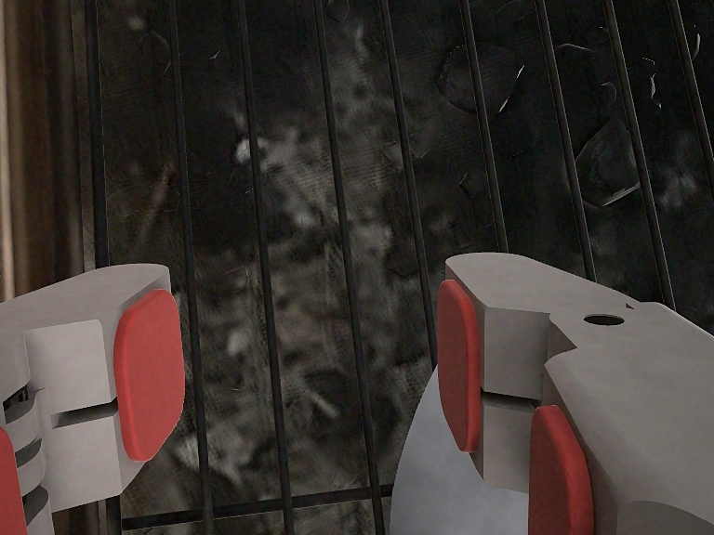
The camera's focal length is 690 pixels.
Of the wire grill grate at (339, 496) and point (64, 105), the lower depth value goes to the wire grill grate at (339, 496).
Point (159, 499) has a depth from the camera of twenty-five centimetres.
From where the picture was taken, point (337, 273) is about twenty-seven centimetres away.
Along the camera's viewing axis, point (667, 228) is twenty-seven centimetres out.
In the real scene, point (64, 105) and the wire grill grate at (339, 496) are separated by nineteen centimetres, point to point.
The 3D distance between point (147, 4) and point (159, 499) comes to twenty centimetres.
